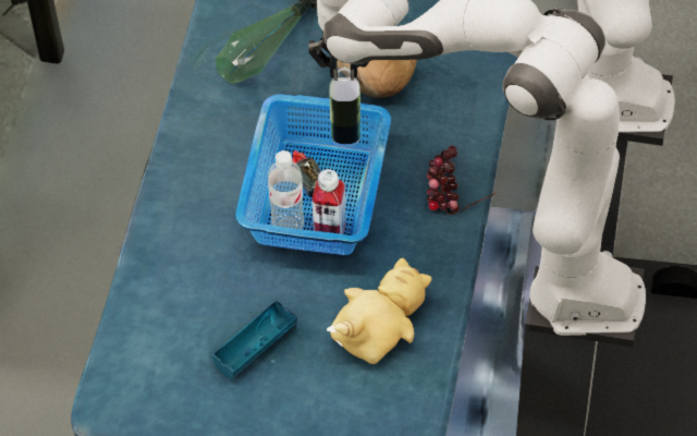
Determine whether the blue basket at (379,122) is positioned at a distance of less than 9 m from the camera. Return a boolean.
true
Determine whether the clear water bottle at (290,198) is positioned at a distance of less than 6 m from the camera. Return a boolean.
true
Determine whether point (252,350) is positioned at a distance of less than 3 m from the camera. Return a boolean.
false
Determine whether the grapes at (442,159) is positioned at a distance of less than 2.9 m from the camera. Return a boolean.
false
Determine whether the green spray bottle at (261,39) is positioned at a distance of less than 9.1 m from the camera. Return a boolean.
true
